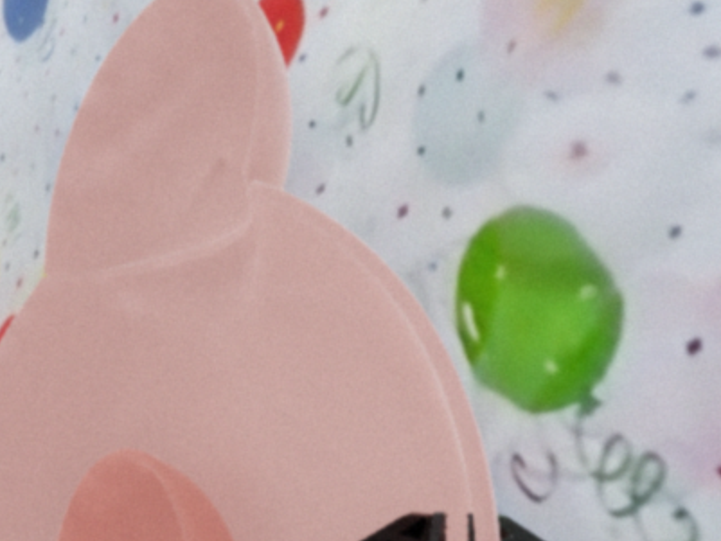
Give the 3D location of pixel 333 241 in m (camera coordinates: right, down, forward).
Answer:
(-0.003, -0.004, 0.110)

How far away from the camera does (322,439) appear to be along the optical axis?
0.14 meters

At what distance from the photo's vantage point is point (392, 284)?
97 millimetres

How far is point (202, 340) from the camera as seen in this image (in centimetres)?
16.4

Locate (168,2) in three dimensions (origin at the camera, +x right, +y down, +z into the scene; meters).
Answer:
(-0.037, -0.052, 0.167)

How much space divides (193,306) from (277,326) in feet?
0.09

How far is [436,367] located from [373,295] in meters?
0.02

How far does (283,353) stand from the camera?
14.7 cm

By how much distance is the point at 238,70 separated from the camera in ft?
0.55

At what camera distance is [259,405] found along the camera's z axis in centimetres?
15.3

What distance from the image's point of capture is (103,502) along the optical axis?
0.523 feet

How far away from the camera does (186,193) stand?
175 mm

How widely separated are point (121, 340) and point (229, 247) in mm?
40

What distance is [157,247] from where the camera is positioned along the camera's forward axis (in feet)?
0.57

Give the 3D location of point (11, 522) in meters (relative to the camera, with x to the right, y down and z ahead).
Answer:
(-0.082, 0.062, 0.186)

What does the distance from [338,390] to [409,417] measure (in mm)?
22
